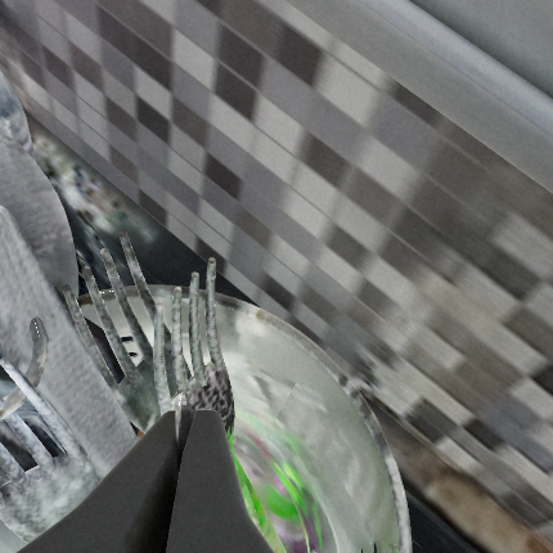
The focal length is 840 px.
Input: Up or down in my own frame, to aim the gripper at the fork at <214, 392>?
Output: down
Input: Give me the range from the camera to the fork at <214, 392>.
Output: 213 millimetres
